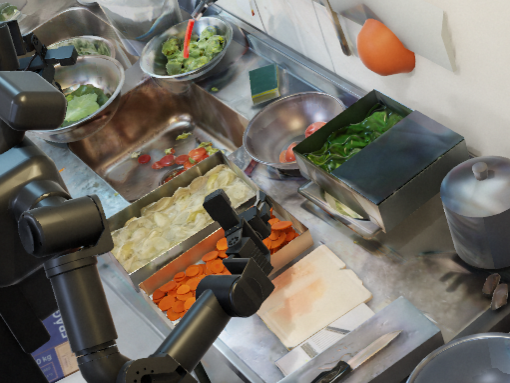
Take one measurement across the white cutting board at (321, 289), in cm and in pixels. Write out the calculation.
True span ≈ 21.3 cm
Opposite edges: (269, 327), (350, 269)
Span in pixels = √((350 - 269)² + (327 - 269)²) = 100 px
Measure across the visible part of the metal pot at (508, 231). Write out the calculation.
True span ≈ 22.6 cm
Opposite edges: (478, 157), (498, 268)
Span in pixels = √((498 - 478)² + (268 - 157)²) = 113 px
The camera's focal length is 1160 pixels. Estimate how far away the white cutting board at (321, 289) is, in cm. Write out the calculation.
Depth = focal length · true span / span in pixels = 1160 · 21.3 / 100 = 247.1 cm
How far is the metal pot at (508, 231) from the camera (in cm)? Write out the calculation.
Depth = focal length · true span / span in pixels = 1160 · 22.6 / 113 = 232.0 cm
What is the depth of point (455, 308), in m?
2.292
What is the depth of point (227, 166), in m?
2.798
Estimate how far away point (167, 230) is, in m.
2.677
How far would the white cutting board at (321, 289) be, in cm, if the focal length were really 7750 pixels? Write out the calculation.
Depth = focal length · true span / span in pixels = 7750 · 21.3 / 100 = 1650.8 cm
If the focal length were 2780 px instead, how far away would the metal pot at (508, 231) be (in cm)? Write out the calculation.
Depth = focal length · true span / span in pixels = 2780 · 22.6 / 113 = 556.0 cm
